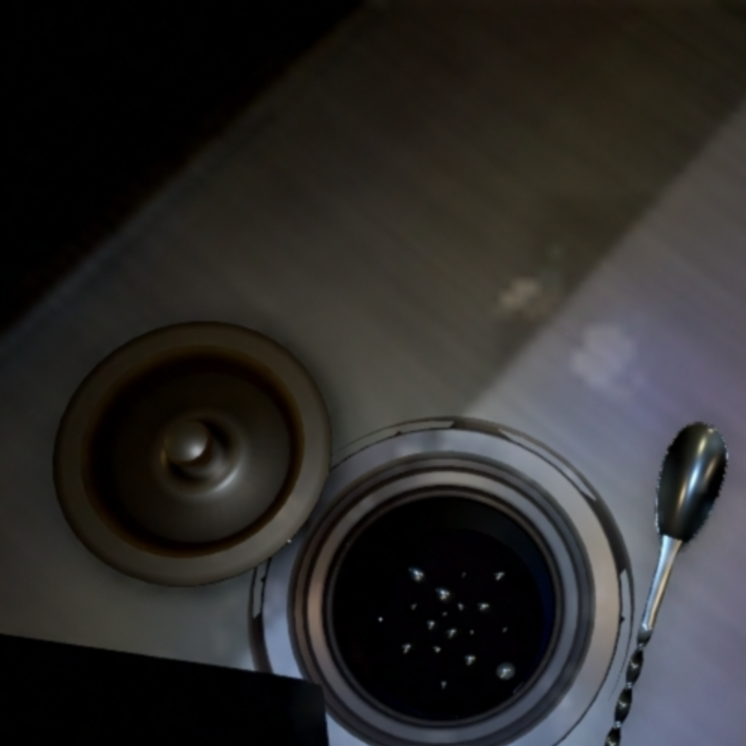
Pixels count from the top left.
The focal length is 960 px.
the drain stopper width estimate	8.2 cm
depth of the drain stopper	28.9 cm
